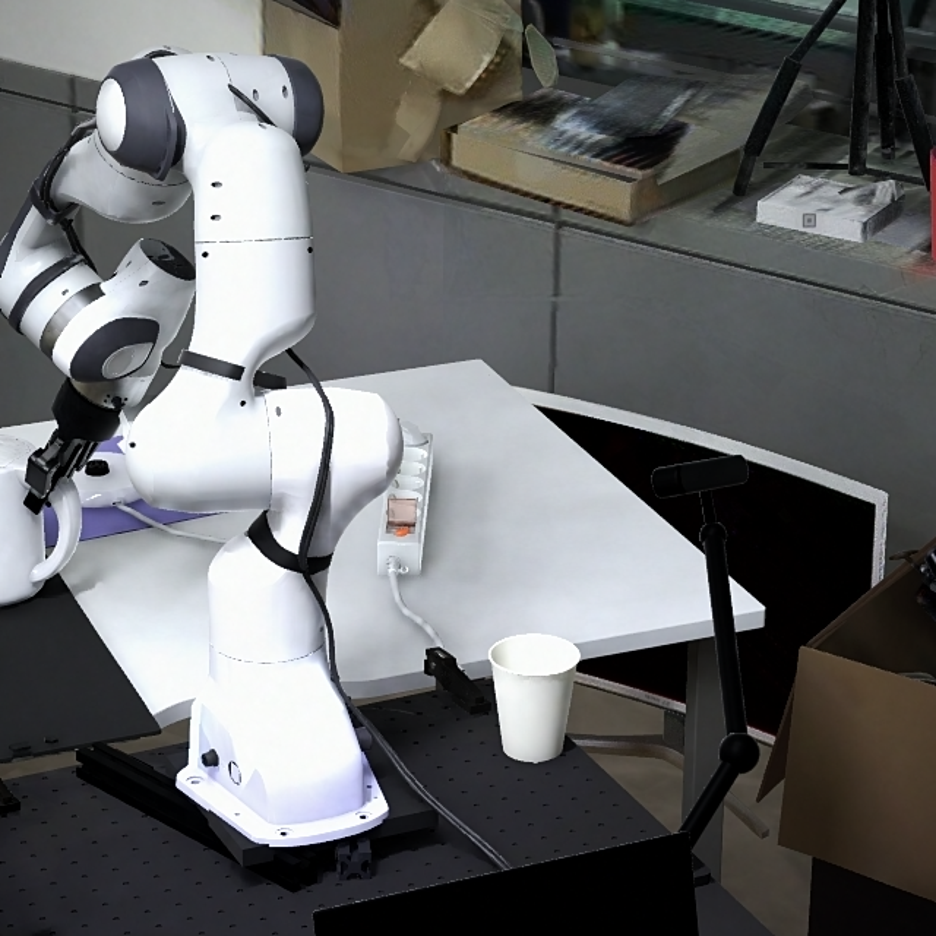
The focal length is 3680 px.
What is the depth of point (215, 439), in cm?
334.9
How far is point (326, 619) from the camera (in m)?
3.45
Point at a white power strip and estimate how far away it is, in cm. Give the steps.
Position in the image: (408, 547)
Opposite edges: (383, 501), (426, 506)
Size in pixels = √((426 − 383)² + (506 − 501)²) = 43 px
Real size ≈ 5.0 cm
Depth = focal length × real size / size in pixels = 3680 × 5.0 / 43 = 427.9 cm
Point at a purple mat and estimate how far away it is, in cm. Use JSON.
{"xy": [100, 519], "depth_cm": 424.6}
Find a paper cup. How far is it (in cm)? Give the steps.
Position in the image: (531, 676)
Opposite edges: (514, 758), (538, 634)
Size in pixels = √((538 − 514)² + (758 − 634)²) = 126 px
Real size ≈ 12.7 cm
Depth = focal length × real size / size in pixels = 3680 × 12.7 / 126 = 370.9 cm
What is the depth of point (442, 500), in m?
4.31
